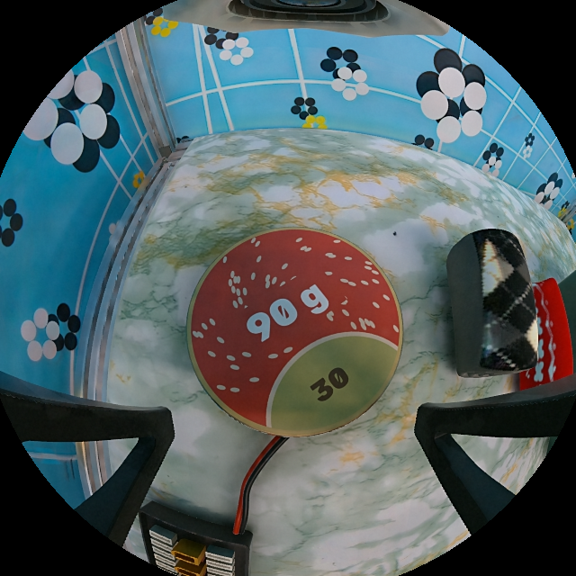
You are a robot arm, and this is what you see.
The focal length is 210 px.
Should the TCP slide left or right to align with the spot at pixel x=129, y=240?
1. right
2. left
2

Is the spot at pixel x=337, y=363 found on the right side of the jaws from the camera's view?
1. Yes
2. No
1

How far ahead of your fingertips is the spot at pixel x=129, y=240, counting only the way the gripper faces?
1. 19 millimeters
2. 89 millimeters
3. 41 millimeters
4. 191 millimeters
2

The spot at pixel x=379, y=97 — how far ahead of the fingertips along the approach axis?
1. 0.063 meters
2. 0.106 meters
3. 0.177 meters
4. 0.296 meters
2

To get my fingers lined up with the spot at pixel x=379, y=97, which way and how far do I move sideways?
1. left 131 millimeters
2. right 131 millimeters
2

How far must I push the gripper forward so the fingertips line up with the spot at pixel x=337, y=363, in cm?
1.7 centimeters.

